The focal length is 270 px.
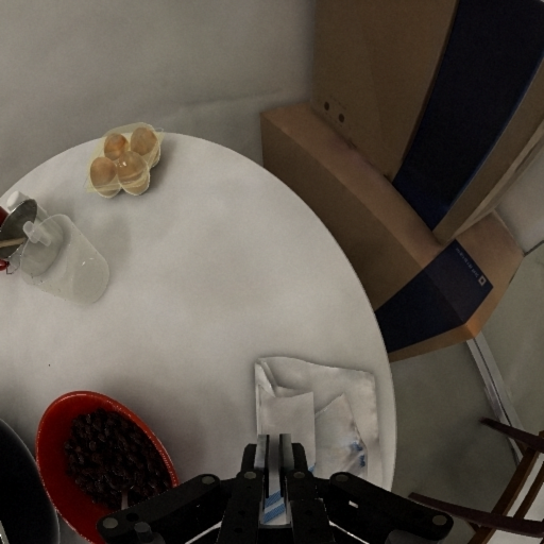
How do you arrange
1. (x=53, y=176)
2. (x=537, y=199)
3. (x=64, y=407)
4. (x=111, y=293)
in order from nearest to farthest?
(x=64, y=407) → (x=111, y=293) → (x=53, y=176) → (x=537, y=199)

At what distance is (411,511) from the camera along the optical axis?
0.198 feet

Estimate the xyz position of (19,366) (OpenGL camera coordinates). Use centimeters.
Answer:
(-33.9, -12.6, -23.2)

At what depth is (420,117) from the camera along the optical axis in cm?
39.3

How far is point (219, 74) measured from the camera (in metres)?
0.569

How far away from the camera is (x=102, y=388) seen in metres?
0.229

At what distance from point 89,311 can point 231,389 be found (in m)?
0.189

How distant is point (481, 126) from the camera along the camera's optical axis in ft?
0.943

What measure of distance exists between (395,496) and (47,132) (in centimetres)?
86.5

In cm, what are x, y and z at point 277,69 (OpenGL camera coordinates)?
(1.7, 57.3, -61.3)

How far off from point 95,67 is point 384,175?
745 mm

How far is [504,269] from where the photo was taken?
483 mm

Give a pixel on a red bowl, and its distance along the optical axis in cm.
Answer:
(56, 427), 17.2 cm

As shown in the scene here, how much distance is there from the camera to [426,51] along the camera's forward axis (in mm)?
287

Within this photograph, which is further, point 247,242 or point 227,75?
point 227,75

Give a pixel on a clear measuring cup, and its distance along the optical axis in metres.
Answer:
(44,264), 0.232 metres

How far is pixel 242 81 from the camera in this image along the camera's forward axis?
2.009 ft

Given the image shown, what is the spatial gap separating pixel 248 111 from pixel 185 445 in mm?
823

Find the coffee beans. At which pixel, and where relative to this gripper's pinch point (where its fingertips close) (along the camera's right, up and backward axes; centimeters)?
(101, 449), offset (-16.6, -6.8, -4.4)

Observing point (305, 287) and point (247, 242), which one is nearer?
point (305, 287)
